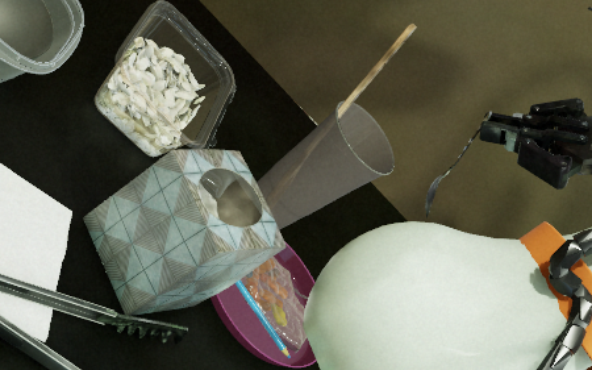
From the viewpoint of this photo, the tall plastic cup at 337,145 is 1312 mm away.
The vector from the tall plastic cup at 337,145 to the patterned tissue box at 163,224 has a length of 270 mm.
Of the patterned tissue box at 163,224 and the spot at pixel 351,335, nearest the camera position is the spot at pixel 351,335.
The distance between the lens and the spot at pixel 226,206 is 1219 mm.
